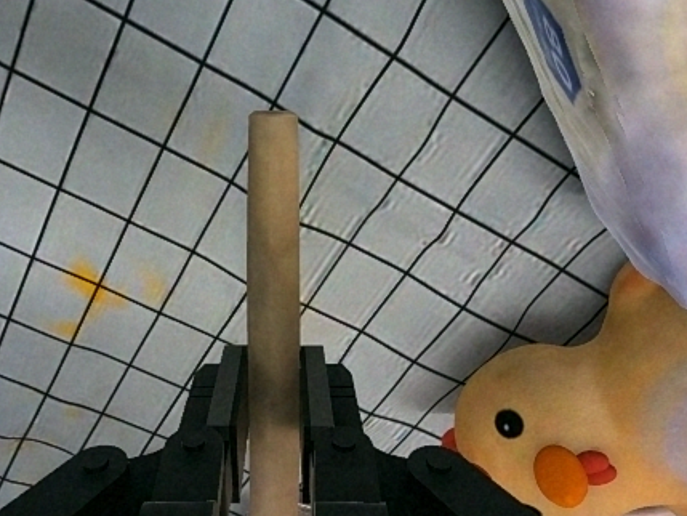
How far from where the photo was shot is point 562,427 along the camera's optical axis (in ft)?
0.94

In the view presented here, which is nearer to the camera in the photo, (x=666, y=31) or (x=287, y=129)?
(x=287, y=129)

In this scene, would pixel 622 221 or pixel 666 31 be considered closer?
pixel 666 31

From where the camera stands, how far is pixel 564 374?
0.30m

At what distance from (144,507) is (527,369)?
25.1cm

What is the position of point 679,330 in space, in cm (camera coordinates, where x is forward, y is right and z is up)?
(28.8, 15.6, -3.4)

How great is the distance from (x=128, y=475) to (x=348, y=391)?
0.183 ft

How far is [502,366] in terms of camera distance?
32.3cm

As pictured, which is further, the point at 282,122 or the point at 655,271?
the point at 655,271

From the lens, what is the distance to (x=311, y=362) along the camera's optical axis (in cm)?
14.9

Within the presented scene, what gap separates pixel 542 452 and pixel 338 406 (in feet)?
0.60

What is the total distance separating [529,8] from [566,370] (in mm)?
179

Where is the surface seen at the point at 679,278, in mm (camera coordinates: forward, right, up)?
(232, 125, -8)

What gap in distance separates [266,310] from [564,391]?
204mm

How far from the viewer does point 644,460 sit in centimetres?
28.2

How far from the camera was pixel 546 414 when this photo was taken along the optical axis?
0.29 m

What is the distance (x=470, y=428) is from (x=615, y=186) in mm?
150

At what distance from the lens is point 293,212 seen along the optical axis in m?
0.14

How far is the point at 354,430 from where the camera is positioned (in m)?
0.12

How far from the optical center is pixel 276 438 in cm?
15.4

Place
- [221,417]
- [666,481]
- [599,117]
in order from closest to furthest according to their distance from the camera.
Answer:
[221,417] < [599,117] < [666,481]

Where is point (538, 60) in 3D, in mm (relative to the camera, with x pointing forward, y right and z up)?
(241, 77, 79)

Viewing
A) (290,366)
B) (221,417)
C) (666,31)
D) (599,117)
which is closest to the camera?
(221,417)
